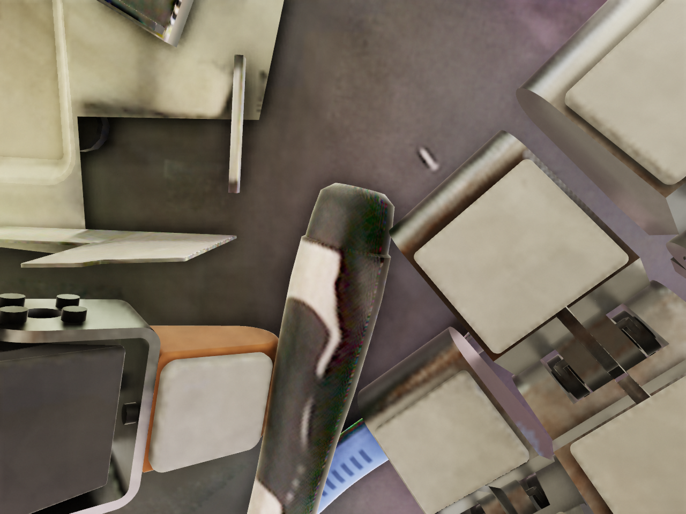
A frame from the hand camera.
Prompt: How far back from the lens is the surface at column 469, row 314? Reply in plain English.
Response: The z-distance from the camera to the surface at column 469, row 314 is 0.07 m.

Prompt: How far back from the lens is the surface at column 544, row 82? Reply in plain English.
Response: The z-distance from the camera to the surface at column 544, row 82 is 0.06 m.

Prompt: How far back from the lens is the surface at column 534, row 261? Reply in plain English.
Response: The z-distance from the camera to the surface at column 534, row 261 is 0.07 m.

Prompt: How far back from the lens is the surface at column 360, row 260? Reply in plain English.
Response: The z-distance from the camera to the surface at column 360, row 260 is 0.09 m.

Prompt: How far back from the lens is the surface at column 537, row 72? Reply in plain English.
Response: The z-distance from the camera to the surface at column 537, row 72 is 0.07 m.

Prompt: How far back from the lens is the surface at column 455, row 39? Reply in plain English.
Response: The z-distance from the camera to the surface at column 455, row 39 is 0.11 m.

